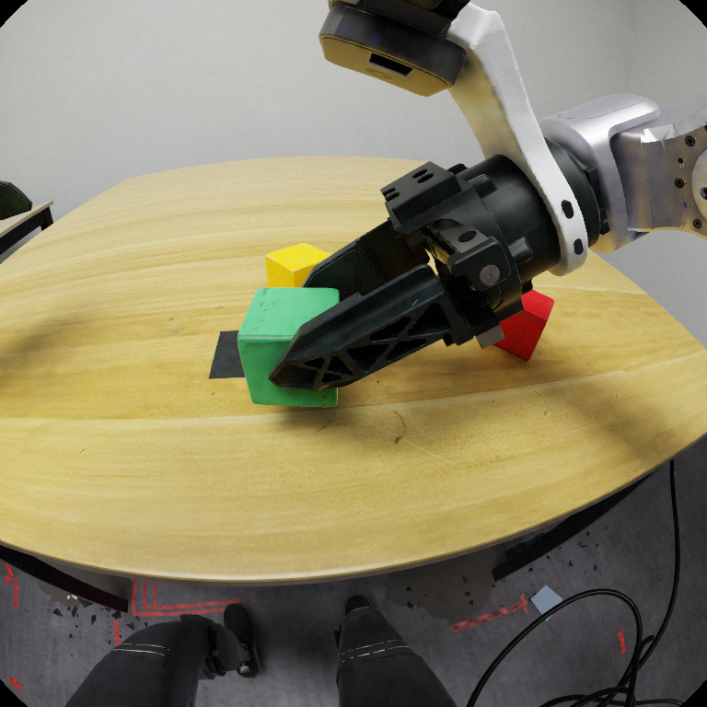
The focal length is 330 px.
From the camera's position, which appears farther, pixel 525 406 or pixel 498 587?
pixel 498 587

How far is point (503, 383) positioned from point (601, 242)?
0.418 ft

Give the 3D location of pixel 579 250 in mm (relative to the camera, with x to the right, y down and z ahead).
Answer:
(75, -34, 89)

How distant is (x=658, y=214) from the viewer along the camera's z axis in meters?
0.08

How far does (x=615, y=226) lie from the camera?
0.289ft

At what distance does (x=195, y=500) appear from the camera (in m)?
0.14

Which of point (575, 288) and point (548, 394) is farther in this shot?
point (575, 288)

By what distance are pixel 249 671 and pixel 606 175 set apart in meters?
0.91

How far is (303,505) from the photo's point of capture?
140 millimetres

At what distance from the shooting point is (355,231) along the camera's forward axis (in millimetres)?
409

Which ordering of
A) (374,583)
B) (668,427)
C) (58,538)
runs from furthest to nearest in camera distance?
(374,583)
(668,427)
(58,538)

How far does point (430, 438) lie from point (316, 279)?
103mm

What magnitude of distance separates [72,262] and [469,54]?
525mm

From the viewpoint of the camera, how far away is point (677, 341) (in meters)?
0.28

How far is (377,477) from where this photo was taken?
15.4cm

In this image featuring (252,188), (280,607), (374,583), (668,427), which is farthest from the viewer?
(374,583)

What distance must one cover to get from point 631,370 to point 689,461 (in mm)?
1636

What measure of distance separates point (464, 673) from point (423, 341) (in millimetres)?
939

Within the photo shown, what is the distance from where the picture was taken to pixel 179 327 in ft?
0.78

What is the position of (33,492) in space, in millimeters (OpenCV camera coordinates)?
(-185, 81, 115)

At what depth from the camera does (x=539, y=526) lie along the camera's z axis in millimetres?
138

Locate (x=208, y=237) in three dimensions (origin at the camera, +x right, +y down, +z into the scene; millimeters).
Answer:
(-188, -150, 385)

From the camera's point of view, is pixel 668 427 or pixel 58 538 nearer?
pixel 58 538
